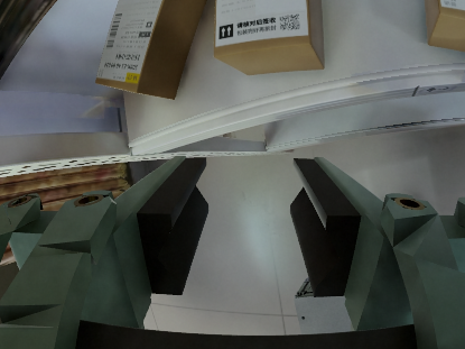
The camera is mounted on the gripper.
Measured sideways from the fingers, the position of the spot at x=176, y=129 is 8.4 cm left.
The TCP reaches the brown box near x=247, y=38 after a tool-frame translation of 0.3 cm left, 7.6 cm up and 12.3 cm forward.
The spot at x=176, y=129 lies ahead of the gripper tips, along the gripper axis, by 21.7 cm.
The alignment correction needed for the spot at x=268, y=116 in the gripper's own frame is 1.7 cm right and 1.0 cm up.
